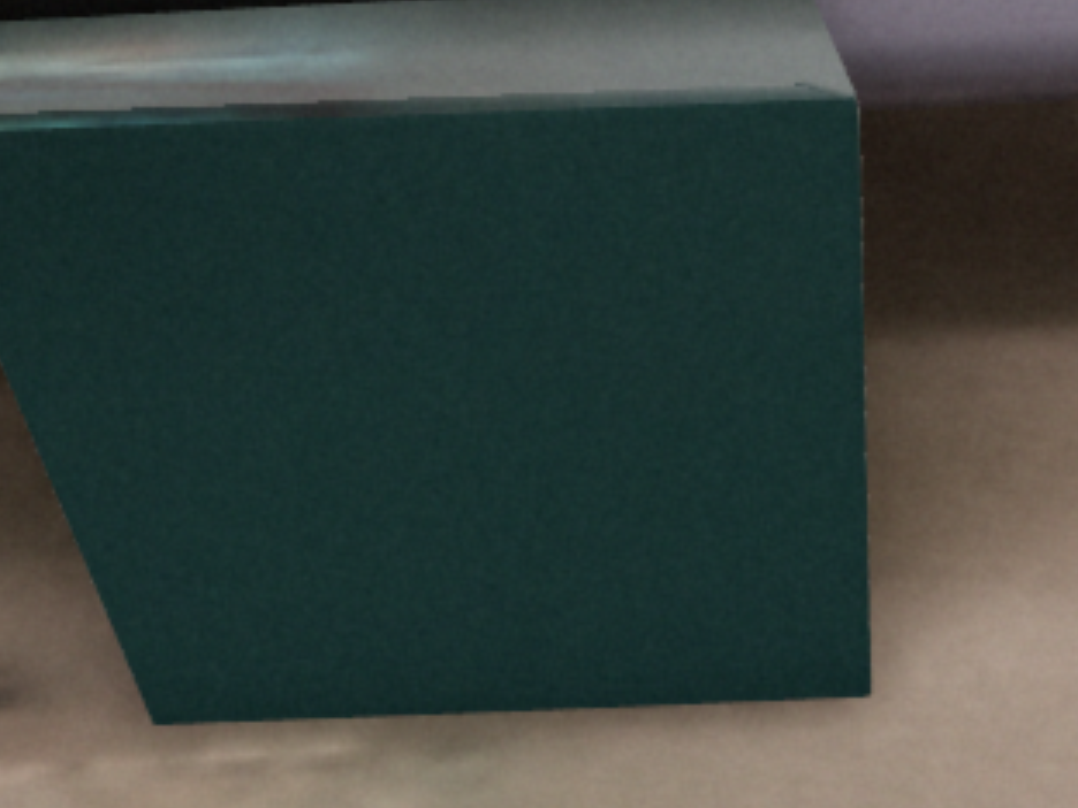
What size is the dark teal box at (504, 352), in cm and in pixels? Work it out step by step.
True size ~ 21.0 cm
Edges: (3, 373), (863, 337)
Size in the image = sqrt((863 - 3)**2 + (373 - 337)**2) = 861 px
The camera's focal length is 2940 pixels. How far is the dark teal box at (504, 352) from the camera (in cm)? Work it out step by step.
Distance = focal length * true size / size in the image = 2940 * 21.0 / 861 = 71.7 cm
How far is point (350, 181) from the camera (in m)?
0.71
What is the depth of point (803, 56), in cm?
73.2
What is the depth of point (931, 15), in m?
0.81
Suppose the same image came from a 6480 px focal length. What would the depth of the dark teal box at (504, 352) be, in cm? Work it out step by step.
Distance = focal length * true size / size in the image = 6480 * 21.0 / 861 = 158.0 cm
